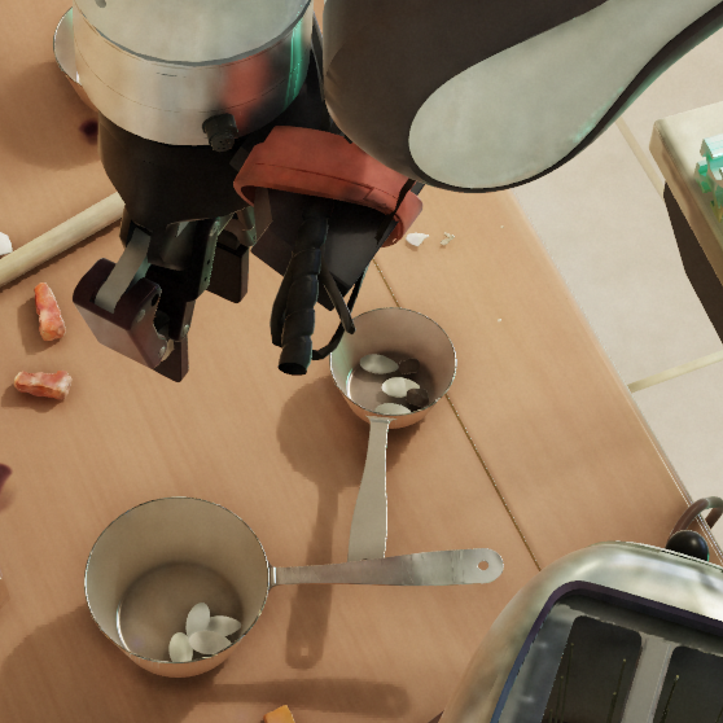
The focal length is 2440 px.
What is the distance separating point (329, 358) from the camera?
1.18 meters

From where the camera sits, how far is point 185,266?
98.9 cm

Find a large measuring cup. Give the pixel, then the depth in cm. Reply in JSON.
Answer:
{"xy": [160, 555], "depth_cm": 114.5}

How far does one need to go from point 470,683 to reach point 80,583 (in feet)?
0.88

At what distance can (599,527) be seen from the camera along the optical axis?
116.8 centimetres

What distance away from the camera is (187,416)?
1.19 m

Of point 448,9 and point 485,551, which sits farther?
point 485,551

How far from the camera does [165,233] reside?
951 mm

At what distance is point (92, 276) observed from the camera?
0.96 meters

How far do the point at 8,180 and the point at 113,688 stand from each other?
0.29 metres

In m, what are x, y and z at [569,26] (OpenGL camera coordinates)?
(0.064, 0.103, -0.751)

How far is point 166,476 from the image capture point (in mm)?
1176

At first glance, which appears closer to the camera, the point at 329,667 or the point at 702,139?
the point at 329,667

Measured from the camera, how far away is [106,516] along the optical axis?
1163 millimetres

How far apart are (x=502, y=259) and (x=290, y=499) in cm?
17.6

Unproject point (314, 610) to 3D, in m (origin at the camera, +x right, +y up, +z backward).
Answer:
(-0.022, -0.116, -1.141)

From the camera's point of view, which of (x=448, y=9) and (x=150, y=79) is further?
(x=150, y=79)

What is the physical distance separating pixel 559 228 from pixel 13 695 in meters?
1.29
